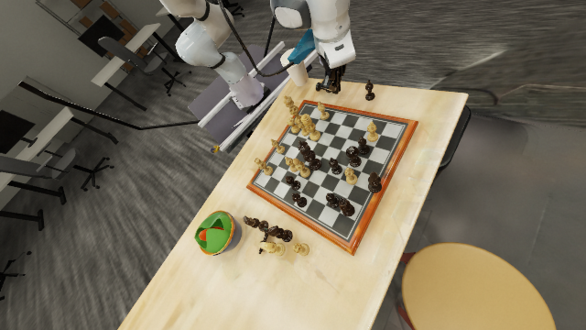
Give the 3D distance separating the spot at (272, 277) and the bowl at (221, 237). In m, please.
Roughly 0.17 m.
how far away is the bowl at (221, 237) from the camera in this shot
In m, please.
Roughly 0.52 m.
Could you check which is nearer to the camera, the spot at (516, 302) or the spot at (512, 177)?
The spot at (516, 302).
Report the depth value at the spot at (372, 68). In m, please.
Roughly 2.00 m.
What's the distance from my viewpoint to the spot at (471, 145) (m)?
Roughly 1.33 m.
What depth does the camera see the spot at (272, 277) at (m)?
Roughly 0.49 m.
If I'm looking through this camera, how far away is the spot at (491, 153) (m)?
Roughly 1.26 m.
